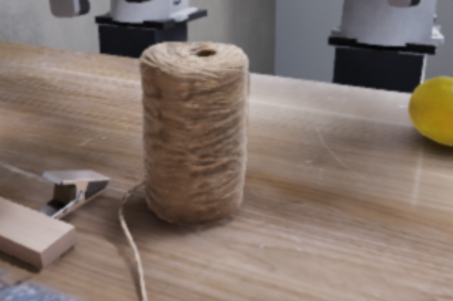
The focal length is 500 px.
Question: In this picture, how far from the camera is the brown thread spool at [189, 191] (centimetres)? Tell me briefly.
Answer: The brown thread spool at [189, 191] has a depth from the camera of 31 cm.

Question: Quick one: is the brown thread spool at [189, 191] under 10 cm wide? Write 1 for yes and 0 for no.
Answer: 1

Question: Estimate the physical length of the brown thread spool at [189, 191] from the picture. Use centimetres. Tell me briefly.
Answer: Along its longest axis, the brown thread spool at [189, 191] measures 12 cm.

